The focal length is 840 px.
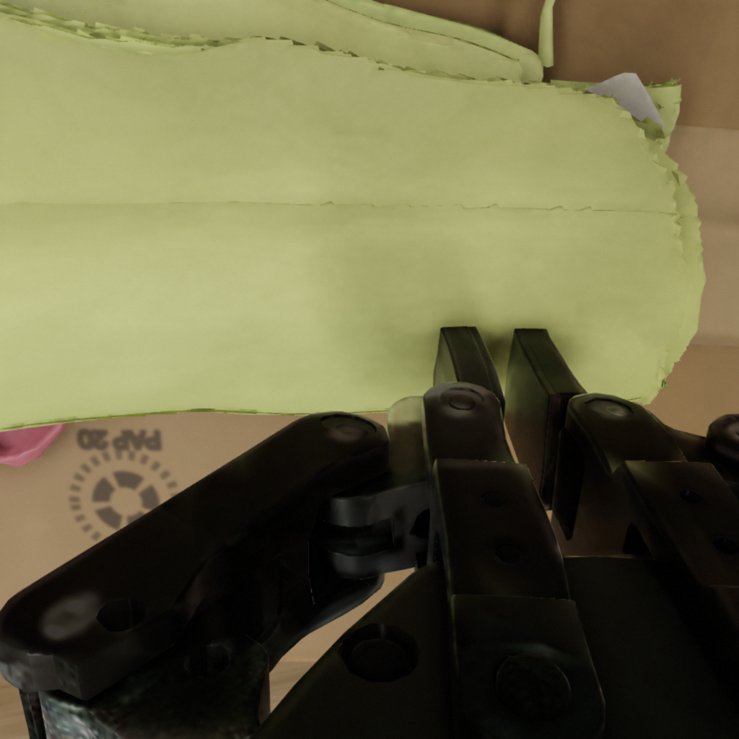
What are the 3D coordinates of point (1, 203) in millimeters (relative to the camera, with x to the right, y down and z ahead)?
(-69, -31, 158)

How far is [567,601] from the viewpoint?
7.7 centimetres

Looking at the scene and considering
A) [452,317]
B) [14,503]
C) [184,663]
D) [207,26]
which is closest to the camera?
[184,663]

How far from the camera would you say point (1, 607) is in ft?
1.014

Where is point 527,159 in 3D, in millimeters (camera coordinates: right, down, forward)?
(31, -41, 166)

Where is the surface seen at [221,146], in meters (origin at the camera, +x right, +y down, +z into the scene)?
(-0.028, -0.043, 0.163)

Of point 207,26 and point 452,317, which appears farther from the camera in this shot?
point 207,26

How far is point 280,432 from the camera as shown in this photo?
11.9cm

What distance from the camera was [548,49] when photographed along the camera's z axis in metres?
0.226

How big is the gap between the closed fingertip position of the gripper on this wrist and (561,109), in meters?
0.057

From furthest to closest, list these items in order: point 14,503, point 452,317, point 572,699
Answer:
1. point 14,503
2. point 452,317
3. point 572,699

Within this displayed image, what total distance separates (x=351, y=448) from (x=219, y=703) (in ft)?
0.133

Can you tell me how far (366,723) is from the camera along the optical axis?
7.6 centimetres

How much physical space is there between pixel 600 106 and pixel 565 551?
97 mm

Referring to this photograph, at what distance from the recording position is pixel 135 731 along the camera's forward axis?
0.081 m

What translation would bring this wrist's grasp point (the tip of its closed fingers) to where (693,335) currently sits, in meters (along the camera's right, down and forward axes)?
(0.044, -0.007, 0.003)

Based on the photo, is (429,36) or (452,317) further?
(429,36)

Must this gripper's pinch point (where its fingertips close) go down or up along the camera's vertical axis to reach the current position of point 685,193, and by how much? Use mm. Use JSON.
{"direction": "up", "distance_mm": 36}

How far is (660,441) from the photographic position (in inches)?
4.70

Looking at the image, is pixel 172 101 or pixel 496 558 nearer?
pixel 496 558

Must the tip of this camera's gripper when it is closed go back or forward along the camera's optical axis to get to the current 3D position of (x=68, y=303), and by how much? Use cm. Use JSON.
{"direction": "back", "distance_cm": 1.8}

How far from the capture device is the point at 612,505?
111mm

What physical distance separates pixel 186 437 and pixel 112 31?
14.3 cm

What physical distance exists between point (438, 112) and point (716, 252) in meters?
0.133

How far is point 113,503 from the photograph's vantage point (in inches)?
11.59

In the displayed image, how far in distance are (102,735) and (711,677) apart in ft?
0.197

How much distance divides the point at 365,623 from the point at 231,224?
9.0 centimetres
